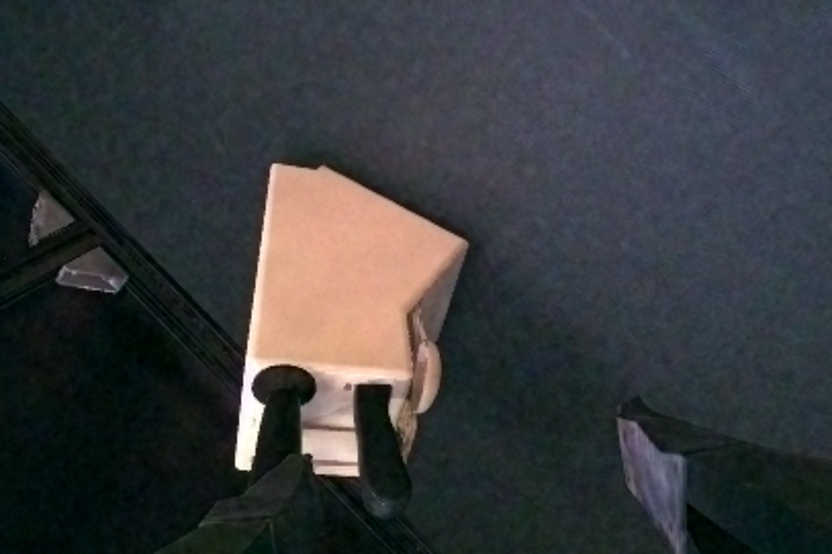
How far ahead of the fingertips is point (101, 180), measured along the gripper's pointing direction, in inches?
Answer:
14.2 inches.
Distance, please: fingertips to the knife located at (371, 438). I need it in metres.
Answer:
The fingertips are 0.118 metres from the knife located at (371, 438).
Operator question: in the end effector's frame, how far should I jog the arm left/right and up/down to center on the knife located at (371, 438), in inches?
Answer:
The in-plane displacement from the gripper axis to the knife located at (371, 438) amounts to 0.9 inches to the left and 2.5 inches down.
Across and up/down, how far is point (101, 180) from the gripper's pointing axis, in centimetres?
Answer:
To center point (101, 180) on the tool axis, the gripper moves 19.7 centimetres to the left and 3.1 centimetres down.
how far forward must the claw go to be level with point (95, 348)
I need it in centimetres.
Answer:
Roughly 30.8 centimetres ahead of the tips.
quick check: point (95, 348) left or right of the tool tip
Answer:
Left!
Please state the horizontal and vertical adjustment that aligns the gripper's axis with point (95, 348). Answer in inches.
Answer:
To line the gripper up with point (95, 348) in its own frame, it should move 7.9 inches to the left and 5.0 inches down.
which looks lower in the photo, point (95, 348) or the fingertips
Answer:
In the photo, the fingertips appear lower than point (95, 348).
